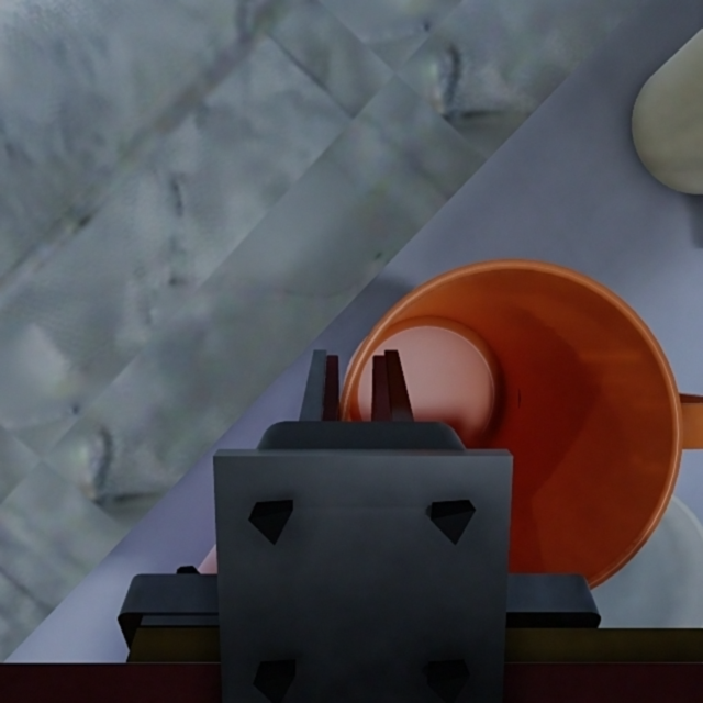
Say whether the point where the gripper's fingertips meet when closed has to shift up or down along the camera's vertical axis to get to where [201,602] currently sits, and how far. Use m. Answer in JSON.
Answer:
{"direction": "down", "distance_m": 0.024}

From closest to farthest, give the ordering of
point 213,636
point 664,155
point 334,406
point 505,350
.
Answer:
point 213,636, point 334,406, point 505,350, point 664,155

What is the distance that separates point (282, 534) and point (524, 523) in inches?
5.30

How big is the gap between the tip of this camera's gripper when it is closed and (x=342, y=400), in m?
0.024

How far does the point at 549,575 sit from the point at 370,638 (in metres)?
0.039

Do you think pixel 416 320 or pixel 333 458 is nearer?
pixel 333 458

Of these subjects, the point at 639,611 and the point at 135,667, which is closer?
the point at 135,667

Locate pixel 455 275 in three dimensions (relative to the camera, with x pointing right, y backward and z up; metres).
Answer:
(0.024, -0.128, 0.017)

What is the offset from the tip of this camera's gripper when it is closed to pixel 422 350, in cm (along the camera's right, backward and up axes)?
(2.8, -7.9, 1.1)

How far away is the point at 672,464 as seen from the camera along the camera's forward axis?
13.3cm

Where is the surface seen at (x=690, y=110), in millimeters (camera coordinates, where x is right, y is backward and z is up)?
(141, -235, 101)

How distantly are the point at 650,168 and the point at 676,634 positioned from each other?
0.261 meters

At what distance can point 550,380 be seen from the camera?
19.0cm

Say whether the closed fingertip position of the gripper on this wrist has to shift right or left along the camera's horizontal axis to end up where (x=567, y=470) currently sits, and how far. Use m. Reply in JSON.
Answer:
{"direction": "right", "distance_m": 0.065}

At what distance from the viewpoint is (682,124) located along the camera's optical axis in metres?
0.242

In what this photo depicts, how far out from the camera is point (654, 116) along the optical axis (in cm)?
26.0

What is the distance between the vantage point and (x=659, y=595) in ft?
0.772

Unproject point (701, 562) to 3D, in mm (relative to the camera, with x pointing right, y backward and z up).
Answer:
(135, -218, -82)

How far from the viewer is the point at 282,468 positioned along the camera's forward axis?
0.051m

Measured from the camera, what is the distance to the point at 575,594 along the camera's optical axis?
0.259 ft

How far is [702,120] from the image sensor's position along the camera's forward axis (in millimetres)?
231

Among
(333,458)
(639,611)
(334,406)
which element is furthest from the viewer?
(639,611)

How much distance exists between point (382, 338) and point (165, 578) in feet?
0.516

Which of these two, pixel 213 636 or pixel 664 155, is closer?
pixel 213 636

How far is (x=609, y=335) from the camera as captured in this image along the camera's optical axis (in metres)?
0.145

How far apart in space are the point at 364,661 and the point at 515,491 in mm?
145
